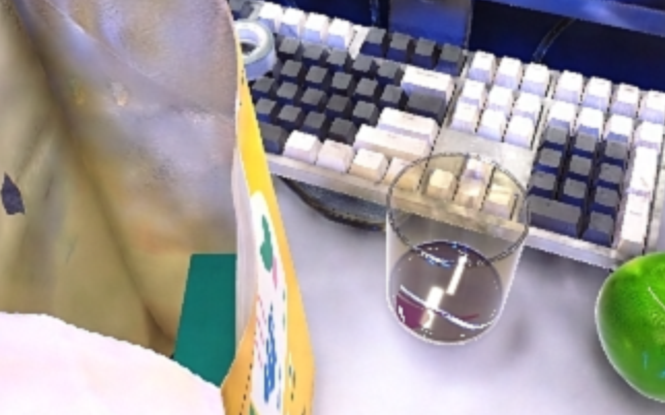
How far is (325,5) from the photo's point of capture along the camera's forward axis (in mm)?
684

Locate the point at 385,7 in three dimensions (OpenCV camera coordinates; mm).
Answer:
(43, -165, 660)

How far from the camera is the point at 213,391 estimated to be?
0.583 ft

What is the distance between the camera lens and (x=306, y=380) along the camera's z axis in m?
0.444

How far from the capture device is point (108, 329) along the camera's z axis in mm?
407

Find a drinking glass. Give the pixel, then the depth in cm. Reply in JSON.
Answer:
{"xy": [451, 246], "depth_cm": 52.8}

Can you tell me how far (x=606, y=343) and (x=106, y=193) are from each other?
283mm

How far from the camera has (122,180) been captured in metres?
0.368

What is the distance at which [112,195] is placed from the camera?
1.249 feet

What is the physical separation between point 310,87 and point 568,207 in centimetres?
19.5

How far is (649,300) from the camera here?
43.6 centimetres

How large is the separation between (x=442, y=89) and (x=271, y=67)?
12.3cm

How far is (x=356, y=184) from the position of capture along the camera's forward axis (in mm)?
532

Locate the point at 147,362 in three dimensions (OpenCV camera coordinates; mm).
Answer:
(-41, 34, 186)
